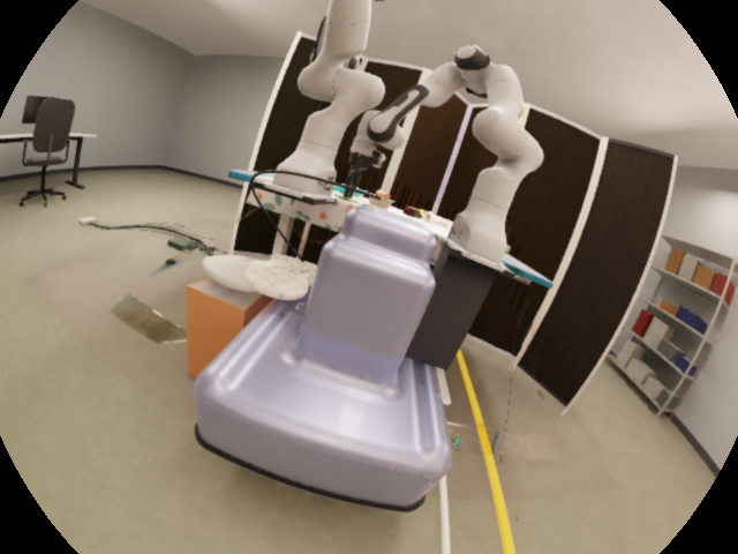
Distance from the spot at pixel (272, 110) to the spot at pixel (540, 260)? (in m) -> 2.02 m
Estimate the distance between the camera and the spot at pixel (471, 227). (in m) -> 0.62 m
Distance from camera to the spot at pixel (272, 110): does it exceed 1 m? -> yes
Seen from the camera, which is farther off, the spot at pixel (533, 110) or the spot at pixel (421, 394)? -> the spot at pixel (533, 110)
